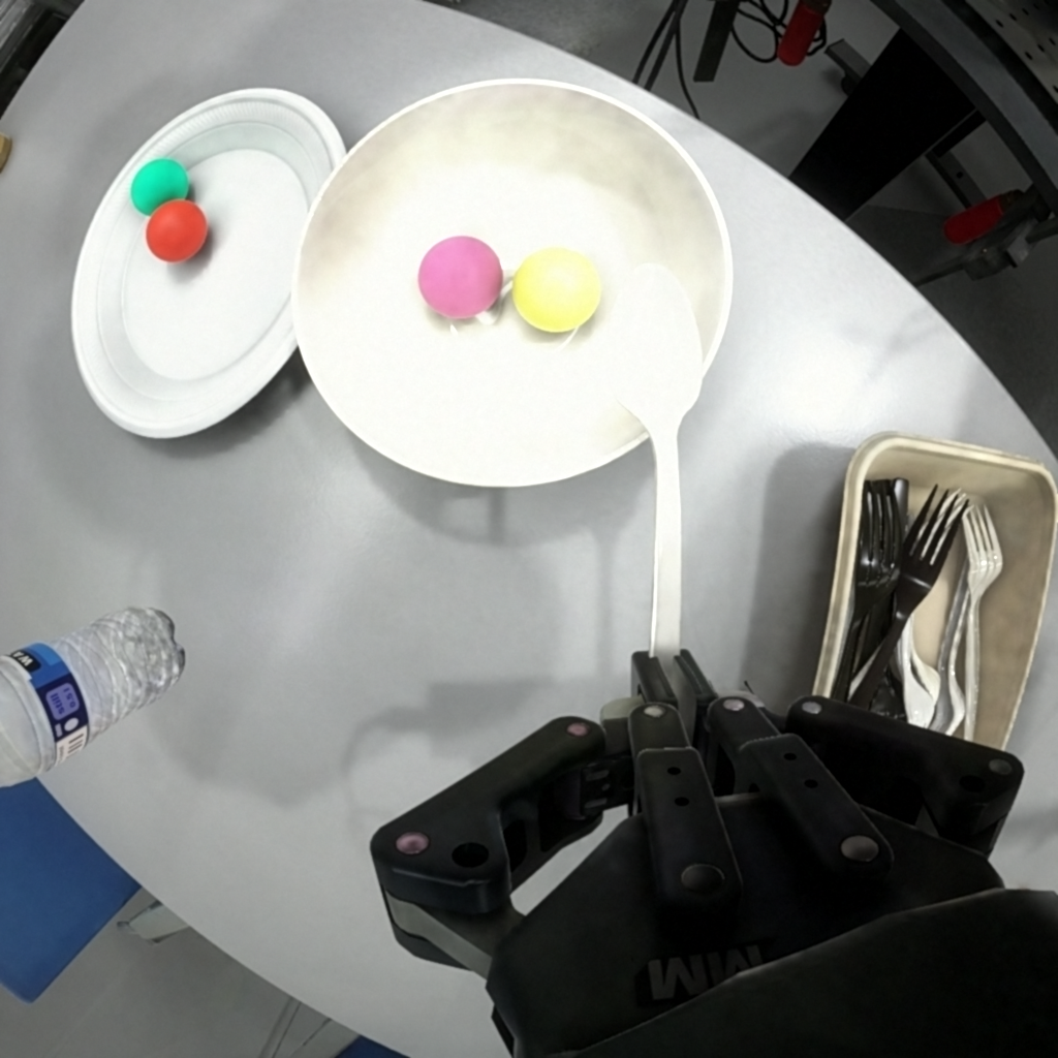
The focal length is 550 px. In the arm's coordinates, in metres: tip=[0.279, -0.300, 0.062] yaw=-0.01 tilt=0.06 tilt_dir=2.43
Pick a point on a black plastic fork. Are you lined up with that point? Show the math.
Black plastic fork: at (871, 571)
Where the gripper would land: (628, 590)
Error right in the image ≈ 0.121 m
Error up in the image ≈ 0.011 m
Image right, in the arm's axes = (cos(yaw), sin(yaw)) = (cos(-0.01), sin(-0.01)) = (1.000, -0.010)
Image up, in the arm's axes = (-sin(yaw), cos(yaw)) = (0.010, 1.000)
Move = error right × image right + error up × image up = 0.121 × (1.000, -0.010) + 0.011 × (0.010, 1.000) = (0.121, 0.010) m
Goal = tip + move = (0.279, -0.300) + (0.121, 0.010) = (0.400, -0.290) m
Length of the move = √(0.121² + 0.010²) = 0.121 m
Lined up (within 0.02 m)? 0.121 ≥ 0.02, so no
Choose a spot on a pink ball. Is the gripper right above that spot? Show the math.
Pink ball: at (452, 266)
Where the gripper would land: (628, 590)
Error right in the image ≈ -0.074 m
Error up in the image ≈ 0.155 m
Image right, in the arm's axes = (cos(yaw), sin(yaw)) = (cos(-0.01), sin(-0.01)) = (1.000, -0.010)
Image up, in the arm's axes = (-sin(yaw), cos(yaw)) = (0.010, 1.000)
Move = error right × image right + error up × image up = -0.074 × (1.000, -0.010) + 0.155 × (0.010, 1.000) = (-0.072, 0.156) m
Goal = tip + move = (0.279, -0.300) + (-0.072, 0.156) = (0.207, -0.144) m
Length of the move = √((-0.072)² + 0.156²) = 0.172 m
Lined up (within 0.02 m)? 0.172 ≥ 0.02, so no
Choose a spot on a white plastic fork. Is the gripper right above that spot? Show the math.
White plastic fork: at (988, 564)
Where the gripper would land: (628, 590)
Error right in the image ≈ 0.212 m
Error up in the image ≈ 0.008 m
Image right, in the arm's axes = (cos(yaw), sin(yaw)) = (cos(-0.01), sin(-0.01)) = (1.000, -0.010)
Image up, in the arm's axes = (-sin(yaw), cos(yaw)) = (0.010, 1.000)
Move = error right × image right + error up × image up = 0.212 × (1.000, -0.010) + 0.008 × (0.010, 1.000) = (0.212, 0.006) m
Goal = tip + move = (0.279, -0.300) + (0.212, 0.006) = (0.491, -0.294) m
Length of the move = √(0.212² + 0.006²) = 0.212 m
Lined up (within 0.02 m)? 0.212 ≥ 0.02, so no
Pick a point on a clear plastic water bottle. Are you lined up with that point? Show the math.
Clear plastic water bottle: at (67, 687)
Where the gripper would land: (628, 590)
Error right in the image ≈ -0.279 m
Error up in the image ≈ -0.026 m
Image right, in the arm's axes = (cos(yaw), sin(yaw)) = (cos(-0.01), sin(-0.01)) = (1.000, -0.010)
Image up, in the arm's axes = (-sin(yaw), cos(yaw)) = (0.010, 1.000)
Move = error right × image right + error up × image up = -0.279 × (1.000, -0.010) + (-0.026) × (0.010, 1.000) = (-0.279, -0.023) m
Goal = tip + move = (0.279, -0.300) + (-0.279, -0.023) = (0.000, -0.323) m
Length of the move = √((-0.279)² + (-0.023)²) = 0.280 m
Lined up (within 0.02 m)? 0.280 ≥ 0.02, so no
